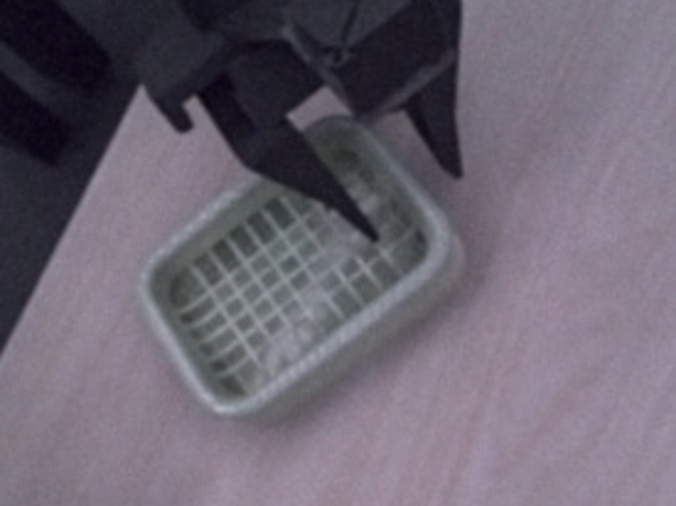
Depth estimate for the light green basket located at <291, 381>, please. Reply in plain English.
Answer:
Looks like 28.1 centimetres.
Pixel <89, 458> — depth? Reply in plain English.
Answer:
Approximately 32.8 centimetres.
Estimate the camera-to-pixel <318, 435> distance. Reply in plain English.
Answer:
30.5 centimetres or so.
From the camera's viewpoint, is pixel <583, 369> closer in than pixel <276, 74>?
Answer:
no
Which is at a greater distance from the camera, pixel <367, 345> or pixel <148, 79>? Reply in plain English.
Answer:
I'd go with pixel <367, 345>.
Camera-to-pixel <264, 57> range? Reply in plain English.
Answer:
The depth is 22.2 centimetres.
